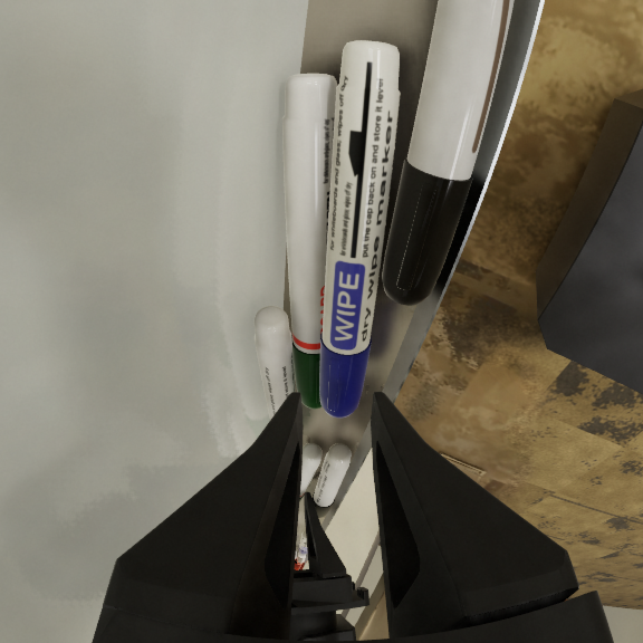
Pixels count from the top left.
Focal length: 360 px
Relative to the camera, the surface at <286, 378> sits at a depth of 0.156 m.
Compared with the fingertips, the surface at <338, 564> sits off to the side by 0.003 m right.
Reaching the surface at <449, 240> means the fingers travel 0.031 m right, 0.050 m up and 0.012 m forward.
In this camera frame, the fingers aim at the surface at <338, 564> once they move down.
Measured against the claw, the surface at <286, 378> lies left.
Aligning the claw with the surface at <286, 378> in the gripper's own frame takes 0.021 m left and 0.022 m down.
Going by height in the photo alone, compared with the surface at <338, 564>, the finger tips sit higher.
